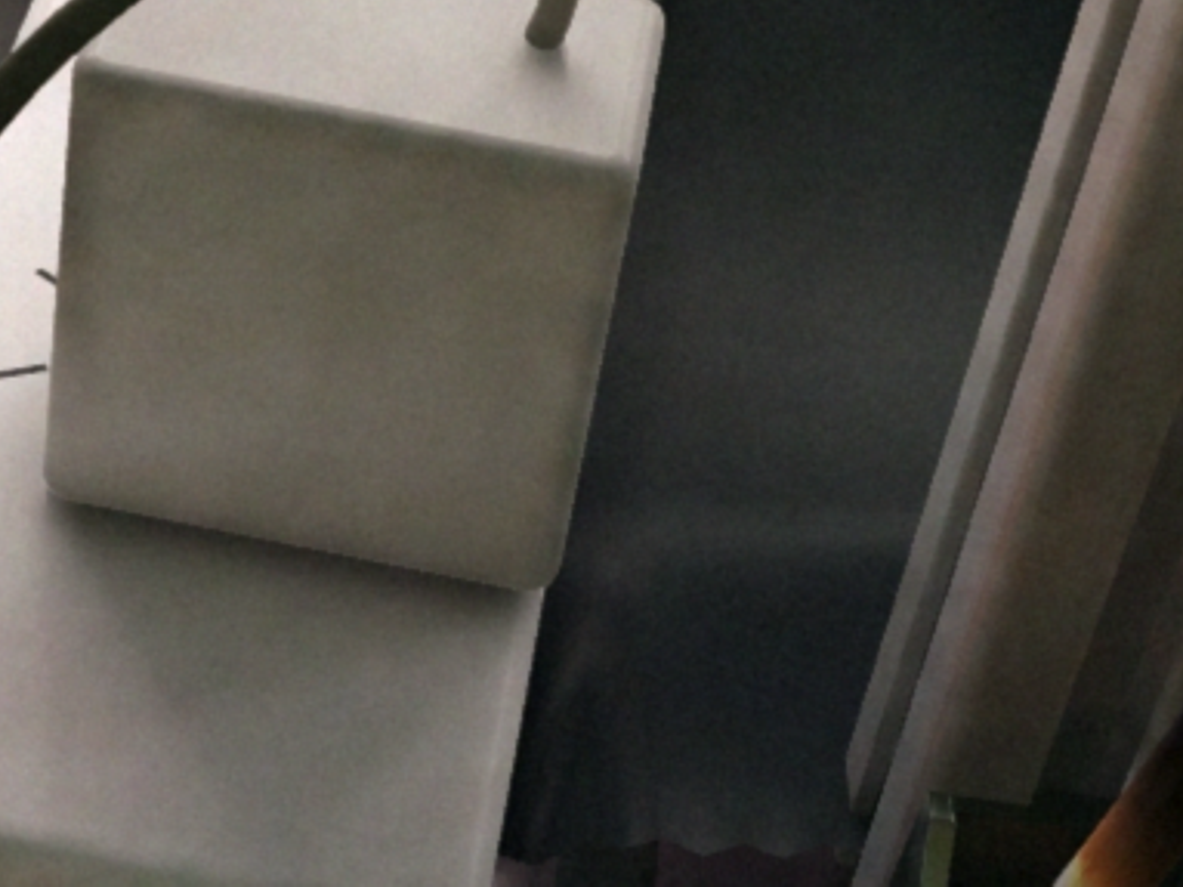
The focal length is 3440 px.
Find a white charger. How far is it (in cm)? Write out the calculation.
Location: (396, 270)
Opposite edges: (62, 188), (614, 299)
Span in the image = √((614 - 62)² + (299 - 188)²) = 563 px
True span ≈ 5.2 cm
Depth = focal length · true span / span in the image = 3440 · 5.2 / 563 = 31.8 cm
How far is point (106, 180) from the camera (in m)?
0.32
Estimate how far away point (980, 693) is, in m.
0.31
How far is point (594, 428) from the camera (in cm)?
40.3
